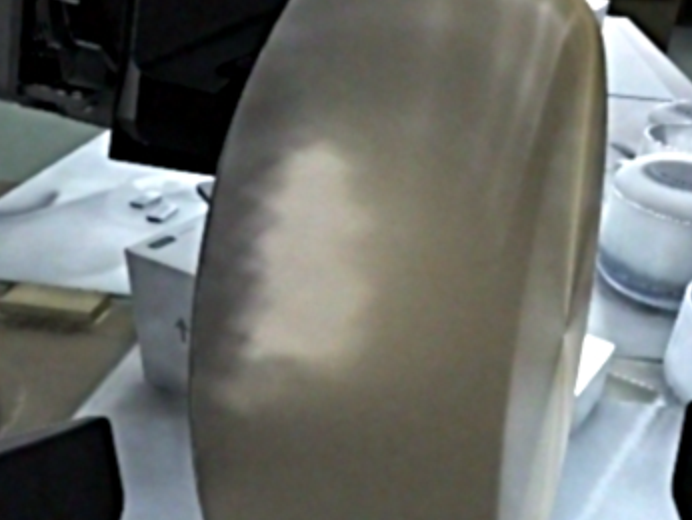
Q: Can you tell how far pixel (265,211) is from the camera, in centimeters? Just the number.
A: 8.3
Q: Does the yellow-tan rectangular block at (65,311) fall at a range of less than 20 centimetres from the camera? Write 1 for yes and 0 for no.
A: 0
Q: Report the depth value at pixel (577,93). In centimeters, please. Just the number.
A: 10.6
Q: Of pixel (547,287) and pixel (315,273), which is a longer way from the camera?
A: pixel (547,287)
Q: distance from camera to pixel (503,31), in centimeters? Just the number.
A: 9.3
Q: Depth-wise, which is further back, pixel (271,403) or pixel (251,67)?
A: pixel (251,67)
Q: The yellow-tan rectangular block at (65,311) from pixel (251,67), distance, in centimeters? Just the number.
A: 42.4
